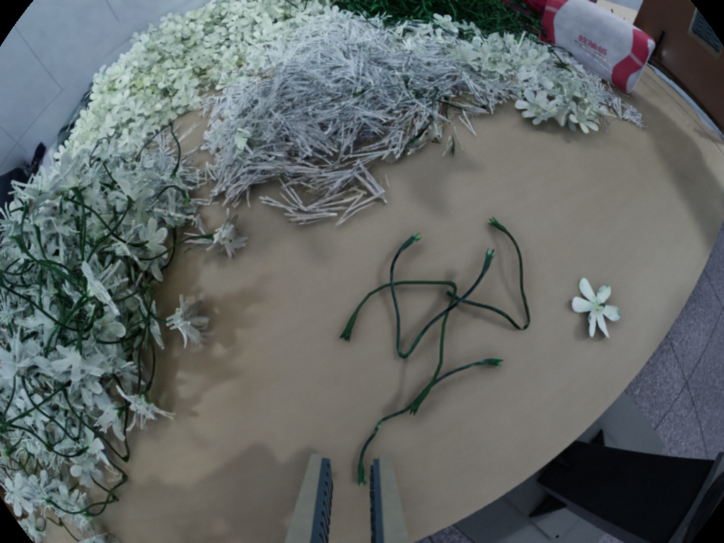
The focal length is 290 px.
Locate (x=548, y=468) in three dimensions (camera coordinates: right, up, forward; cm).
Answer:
(39.1, -41.3, 43.1)

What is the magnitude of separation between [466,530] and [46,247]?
76.4cm

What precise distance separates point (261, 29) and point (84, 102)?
0.314 metres

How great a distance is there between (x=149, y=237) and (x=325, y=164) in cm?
13.3

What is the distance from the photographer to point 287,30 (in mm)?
264

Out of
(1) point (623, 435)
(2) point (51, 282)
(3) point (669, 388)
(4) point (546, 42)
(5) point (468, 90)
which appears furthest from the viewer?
(3) point (669, 388)

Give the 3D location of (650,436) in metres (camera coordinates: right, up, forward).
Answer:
(0.737, -0.422, 0.400)

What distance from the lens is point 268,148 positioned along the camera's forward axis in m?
0.182

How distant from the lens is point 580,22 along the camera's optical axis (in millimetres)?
183

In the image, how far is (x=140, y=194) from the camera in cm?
15.7

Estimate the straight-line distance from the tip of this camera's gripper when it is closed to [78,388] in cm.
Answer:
17.8

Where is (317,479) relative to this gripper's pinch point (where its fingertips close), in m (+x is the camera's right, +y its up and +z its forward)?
(-0.011, 0.008, -0.012)

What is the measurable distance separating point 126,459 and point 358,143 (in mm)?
278

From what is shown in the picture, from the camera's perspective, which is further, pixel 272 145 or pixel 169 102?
pixel 169 102

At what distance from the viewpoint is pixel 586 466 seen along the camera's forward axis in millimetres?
334

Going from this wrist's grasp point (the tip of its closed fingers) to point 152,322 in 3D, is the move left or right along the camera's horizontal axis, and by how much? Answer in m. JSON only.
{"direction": "left", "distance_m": 0.124}

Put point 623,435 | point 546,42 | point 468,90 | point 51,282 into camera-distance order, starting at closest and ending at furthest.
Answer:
point 51,282
point 468,90
point 546,42
point 623,435

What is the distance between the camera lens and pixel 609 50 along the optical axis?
0.180 metres

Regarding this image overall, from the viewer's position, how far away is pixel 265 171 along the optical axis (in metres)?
0.186

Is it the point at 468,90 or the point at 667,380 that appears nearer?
the point at 468,90

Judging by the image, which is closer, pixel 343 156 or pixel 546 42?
pixel 343 156

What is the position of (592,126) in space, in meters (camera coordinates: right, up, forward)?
(0.193, 0.121, 0.170)

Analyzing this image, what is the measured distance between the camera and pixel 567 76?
187 mm

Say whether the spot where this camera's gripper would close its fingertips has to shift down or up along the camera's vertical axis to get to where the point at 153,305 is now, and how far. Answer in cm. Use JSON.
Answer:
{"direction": "up", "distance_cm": 5.6}

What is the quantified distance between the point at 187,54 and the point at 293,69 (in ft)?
0.818

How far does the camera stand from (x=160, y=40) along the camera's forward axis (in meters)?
0.238

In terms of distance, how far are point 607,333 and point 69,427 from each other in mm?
379
